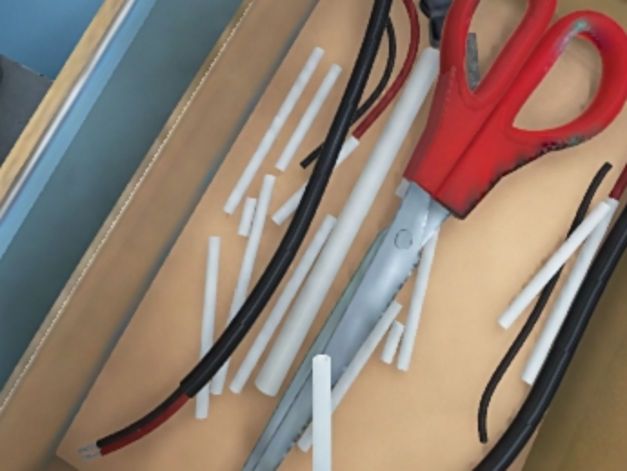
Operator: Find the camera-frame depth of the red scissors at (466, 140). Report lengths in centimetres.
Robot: 13.2 centimetres
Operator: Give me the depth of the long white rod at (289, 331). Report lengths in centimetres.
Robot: 14.3 centimetres
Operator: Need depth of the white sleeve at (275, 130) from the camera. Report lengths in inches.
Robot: 5.7 inches
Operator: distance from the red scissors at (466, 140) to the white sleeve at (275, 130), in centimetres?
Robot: 5.8 centimetres
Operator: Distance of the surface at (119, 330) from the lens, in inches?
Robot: 5.7 inches
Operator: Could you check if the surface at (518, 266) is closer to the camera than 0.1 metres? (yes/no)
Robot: no
